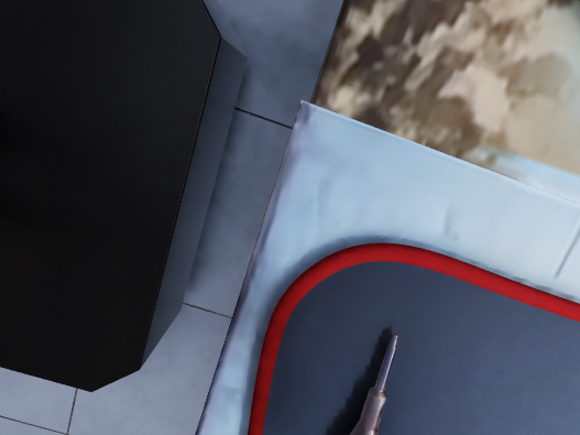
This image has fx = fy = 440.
Prompt: Estimate the camera's range to the point at (182, 328).
A. 4.97 metres
B. 2.83 metres
C. 0.91 metres
D. 1.60 metres
Response: C

Prompt: Distance of the point at (423, 264) from camera < 0.058 metres?
A. No
B. Yes
Response: A

Prompt: What's the difference between how far the point at (171, 301) is and how far the point at (203, 73) is from the camera?
A. 0.29 metres
B. 0.18 metres
C. 0.46 metres
Response: B

Prompt: In three-dimensional space, how far apart are the point at (203, 73) and the point at (171, 301)?
A. 2.23 metres
B. 0.38 metres
C. 1.23 metres
D. 0.68 metres
Response: B

Prompt: Checking: how far is the point at (538, 247) from my camera right now?
A. 0.11 metres
B. 0.16 metres
Response: A

